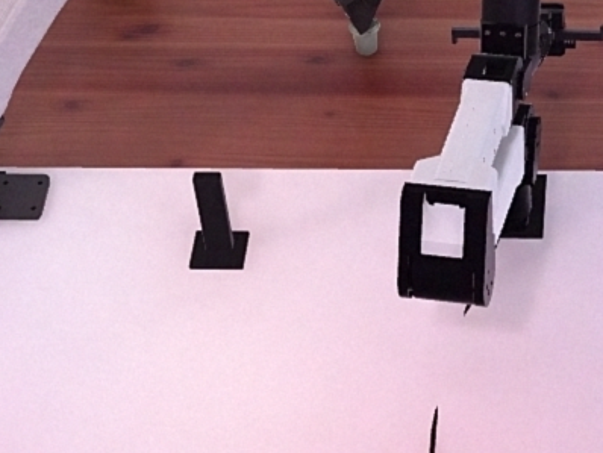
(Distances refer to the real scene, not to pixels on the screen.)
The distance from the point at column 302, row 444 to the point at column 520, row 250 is 34 cm.
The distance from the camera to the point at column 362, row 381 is 242 cm.
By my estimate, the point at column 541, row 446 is 234 cm from the camera.
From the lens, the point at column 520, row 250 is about 252 cm away.
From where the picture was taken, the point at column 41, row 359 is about 249 cm away.
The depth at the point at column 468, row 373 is 241 cm.
